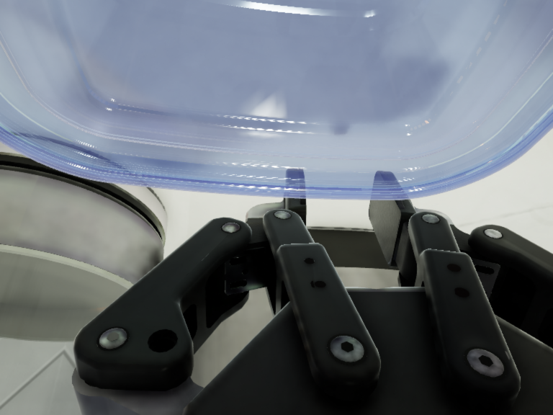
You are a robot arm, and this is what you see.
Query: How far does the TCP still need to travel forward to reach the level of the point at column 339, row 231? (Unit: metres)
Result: Moving straight along its axis, the tool tip reaches the level of the point at column 339, row 231 after 0.106 m.
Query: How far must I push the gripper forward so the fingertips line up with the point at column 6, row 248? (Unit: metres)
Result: Measured along the approach axis, the fingertips are short of the point at column 6, row 248 by 0.006 m.
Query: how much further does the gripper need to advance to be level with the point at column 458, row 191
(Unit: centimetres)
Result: Counting only the direction the gripper points, the point at column 458, row 191 is ahead of the jaw tips by 8.8 cm.
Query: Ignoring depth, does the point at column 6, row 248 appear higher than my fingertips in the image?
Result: No.
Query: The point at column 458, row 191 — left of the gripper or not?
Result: no
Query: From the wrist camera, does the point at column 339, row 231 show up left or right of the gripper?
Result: To bring the tool in line with the point at column 339, row 231, nudge it right.
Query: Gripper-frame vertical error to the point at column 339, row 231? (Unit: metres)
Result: The gripper's vertical error to the point at column 339, row 231, expressed in its own frame, is 0.085 m down.
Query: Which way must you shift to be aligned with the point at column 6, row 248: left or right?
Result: Horizontally, the point at column 6, row 248 is offset from the gripper to the left.
